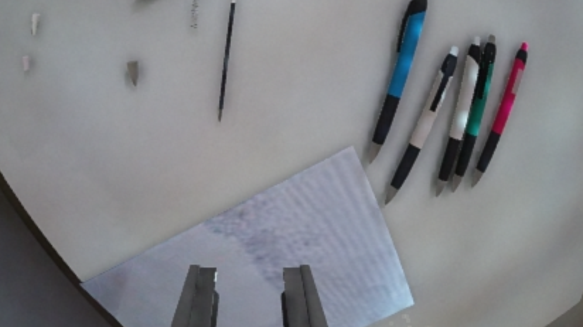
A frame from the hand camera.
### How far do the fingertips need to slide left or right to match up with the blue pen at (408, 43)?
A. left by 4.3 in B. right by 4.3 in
B

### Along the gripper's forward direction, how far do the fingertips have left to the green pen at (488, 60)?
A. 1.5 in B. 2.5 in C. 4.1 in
C

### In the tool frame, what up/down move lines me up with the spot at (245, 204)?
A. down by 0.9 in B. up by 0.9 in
A

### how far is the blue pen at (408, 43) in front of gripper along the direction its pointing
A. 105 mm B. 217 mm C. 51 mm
A

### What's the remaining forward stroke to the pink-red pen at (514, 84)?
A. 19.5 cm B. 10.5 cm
B

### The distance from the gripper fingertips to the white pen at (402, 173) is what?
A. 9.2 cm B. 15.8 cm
B

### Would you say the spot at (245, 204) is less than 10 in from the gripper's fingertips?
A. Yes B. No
A

